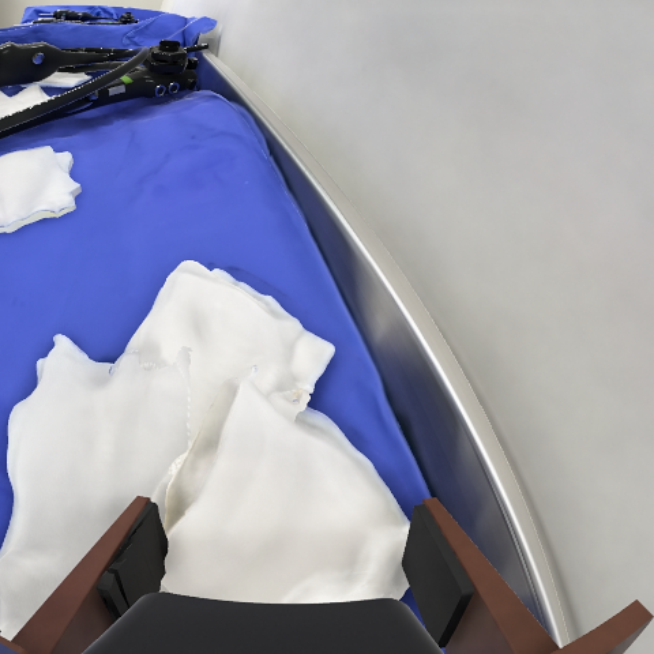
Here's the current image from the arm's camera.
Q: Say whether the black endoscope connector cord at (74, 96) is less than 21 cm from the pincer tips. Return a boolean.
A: false
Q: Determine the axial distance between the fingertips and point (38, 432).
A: Close to 2.4 cm.
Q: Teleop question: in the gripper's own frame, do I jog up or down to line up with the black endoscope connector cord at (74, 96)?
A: In the gripper's own frame, pointing straight at the black endoscope connector cord at (74, 96) requires the gripper to move up.
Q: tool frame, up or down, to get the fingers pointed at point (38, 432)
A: To aim directly at point (38, 432), the end effector must shift, in its own frame, up.
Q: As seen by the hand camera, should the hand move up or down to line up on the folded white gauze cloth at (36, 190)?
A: It has to go up to point at the folded white gauze cloth at (36, 190).
